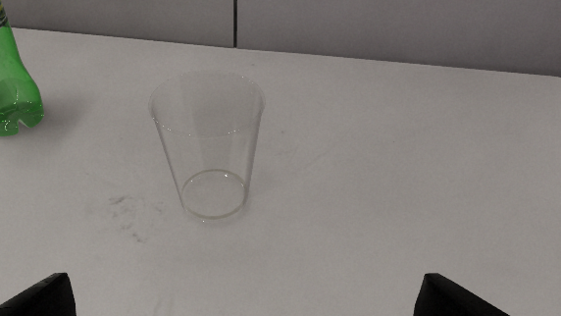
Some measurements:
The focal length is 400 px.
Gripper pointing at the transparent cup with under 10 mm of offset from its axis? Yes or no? no
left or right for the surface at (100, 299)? For the surface at (100, 299), it's left.
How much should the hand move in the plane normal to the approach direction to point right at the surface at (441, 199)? It's 160 mm right and 44 mm down.
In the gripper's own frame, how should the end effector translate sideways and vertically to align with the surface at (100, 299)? It's 94 mm left and 84 mm down.
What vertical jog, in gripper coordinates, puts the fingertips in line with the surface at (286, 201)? You'd move 45 mm down.
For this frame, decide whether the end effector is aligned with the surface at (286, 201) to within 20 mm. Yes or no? no
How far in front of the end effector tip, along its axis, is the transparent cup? 130 mm forward.
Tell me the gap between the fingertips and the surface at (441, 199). 260 mm from the fingertips.
